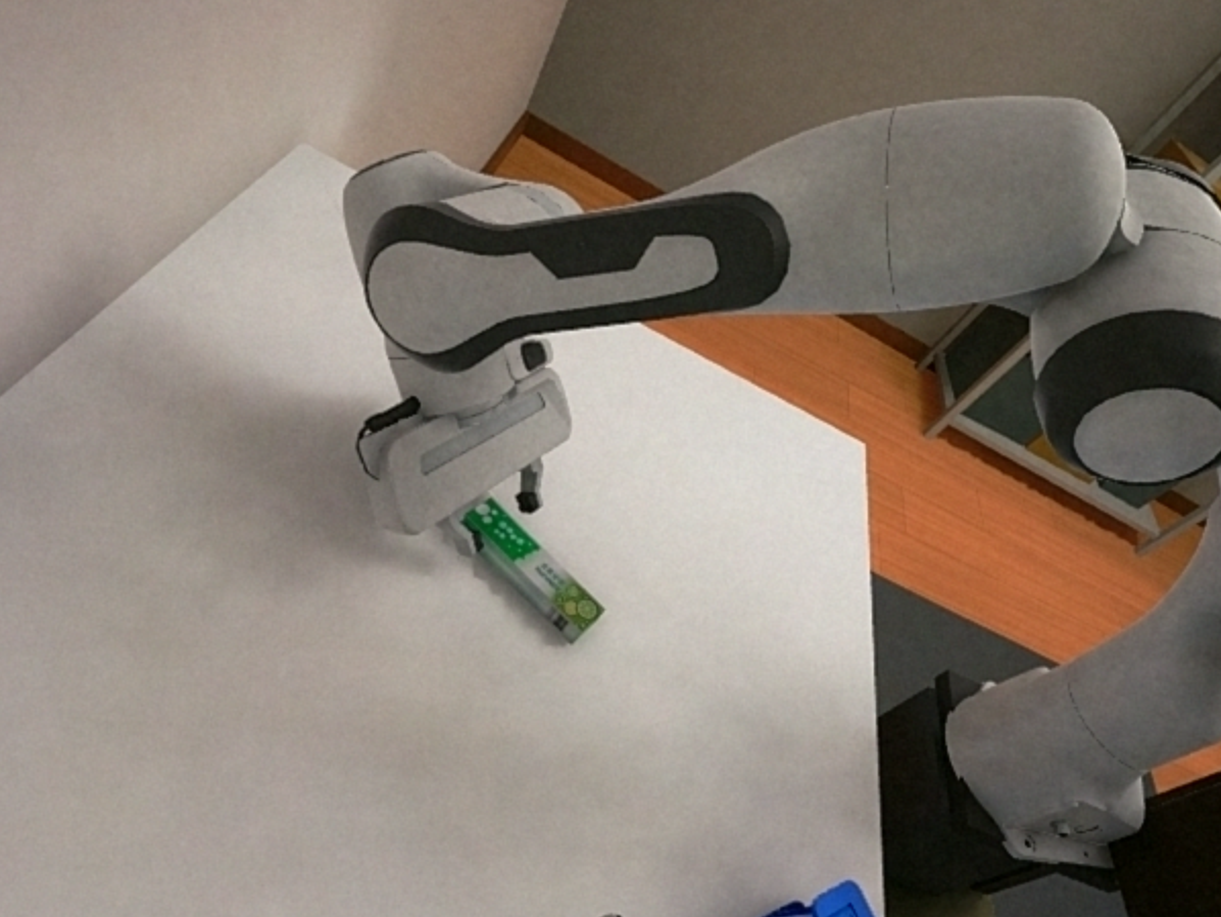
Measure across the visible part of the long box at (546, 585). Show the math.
True size ≈ 14.2 cm
Edges: (471, 510), (589, 628)
Apparent size = √((589 − 471)² + (628 − 510)²) = 167 px
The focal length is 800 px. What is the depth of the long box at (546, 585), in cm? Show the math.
Depth = focal length × true size ÷ apparent size = 800 × 14.2 ÷ 167 = 68.0 cm
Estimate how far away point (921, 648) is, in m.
2.105
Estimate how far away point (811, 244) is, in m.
0.422
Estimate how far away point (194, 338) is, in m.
0.686
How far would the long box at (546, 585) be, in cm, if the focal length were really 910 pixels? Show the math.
Depth = focal length × true size ÷ apparent size = 910 × 14.2 ÷ 167 = 77.4 cm
